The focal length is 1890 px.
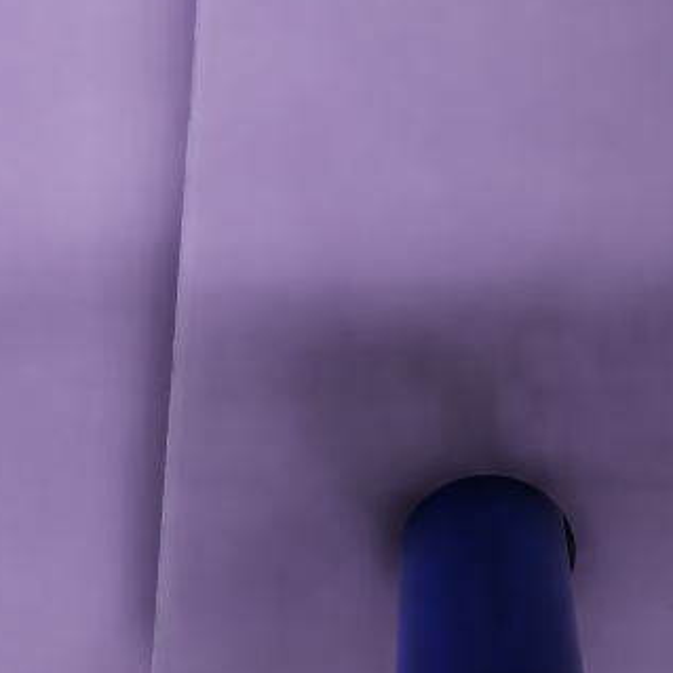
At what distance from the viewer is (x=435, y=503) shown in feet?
0.578

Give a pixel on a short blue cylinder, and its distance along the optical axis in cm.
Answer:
(475,577), 16.0 cm

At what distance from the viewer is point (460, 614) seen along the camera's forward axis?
0.508 feet

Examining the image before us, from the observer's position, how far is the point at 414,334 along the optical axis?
0.173m

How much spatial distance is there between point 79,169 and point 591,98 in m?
0.051

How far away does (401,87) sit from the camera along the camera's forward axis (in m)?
0.164

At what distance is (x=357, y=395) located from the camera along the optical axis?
175 mm

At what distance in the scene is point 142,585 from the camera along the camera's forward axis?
0.199 metres

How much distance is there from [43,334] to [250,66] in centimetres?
4.0

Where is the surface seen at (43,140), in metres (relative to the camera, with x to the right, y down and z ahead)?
(-0.028, -0.019, 0.182)

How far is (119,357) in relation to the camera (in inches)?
7.48

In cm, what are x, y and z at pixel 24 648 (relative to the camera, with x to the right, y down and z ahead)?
(-3.3, 3.3, 20.3)

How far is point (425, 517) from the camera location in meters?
0.175
